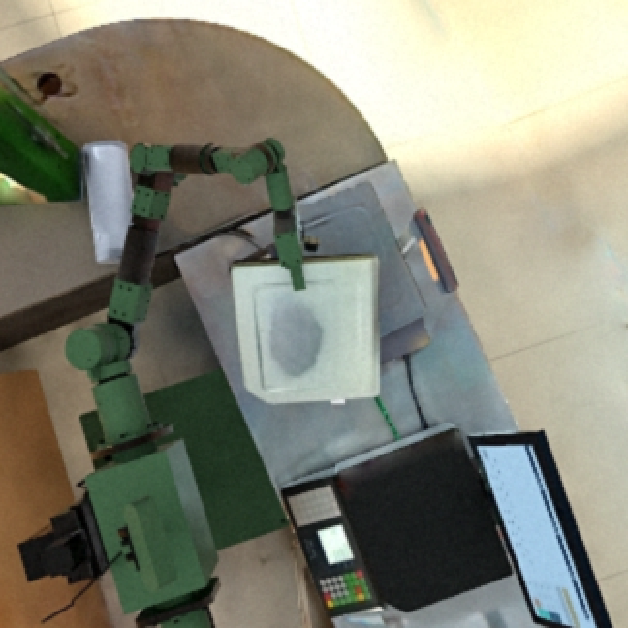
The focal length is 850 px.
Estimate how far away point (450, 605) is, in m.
2.022
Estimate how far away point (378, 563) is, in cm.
189.7
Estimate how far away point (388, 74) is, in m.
2.965
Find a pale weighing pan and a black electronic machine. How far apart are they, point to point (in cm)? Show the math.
Pale weighing pan: pixel (309, 324), depth ≈ 174.7 cm
Black electronic machine: pixel (400, 520), depth ≈ 190.9 cm
Difference across the image ≈ 49.5 cm
Depth difference = 190.9 - 174.7 = 16.2 cm
Straight-line distance = √(difference across the image² + depth difference²) = √(49.5² + 16.2²) = 52.1 cm
